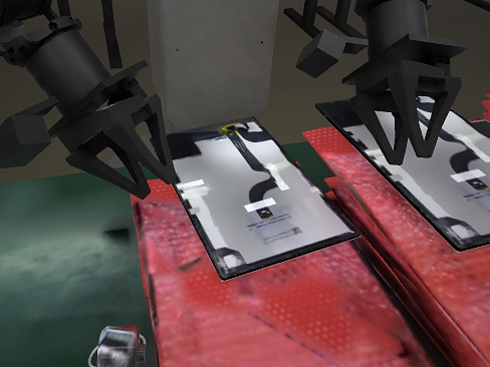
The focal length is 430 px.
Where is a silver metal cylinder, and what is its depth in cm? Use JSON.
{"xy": [125, 344], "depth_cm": 32.8}
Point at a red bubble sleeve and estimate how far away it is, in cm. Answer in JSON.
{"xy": [489, 302], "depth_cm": 31.0}
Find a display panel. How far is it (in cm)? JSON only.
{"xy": [243, 172], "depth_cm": 50.2}
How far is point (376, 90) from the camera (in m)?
0.430
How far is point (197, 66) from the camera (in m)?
0.674
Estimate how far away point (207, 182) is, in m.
0.487
